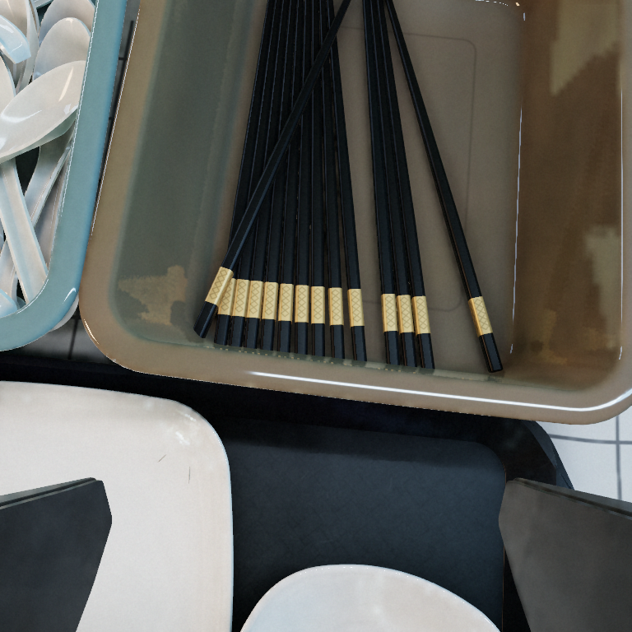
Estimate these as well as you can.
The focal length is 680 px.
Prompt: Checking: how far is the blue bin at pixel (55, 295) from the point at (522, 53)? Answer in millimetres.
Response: 301 mm

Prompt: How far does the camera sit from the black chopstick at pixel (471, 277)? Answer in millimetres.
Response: 358 mm

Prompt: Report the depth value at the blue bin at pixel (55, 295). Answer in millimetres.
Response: 267 mm

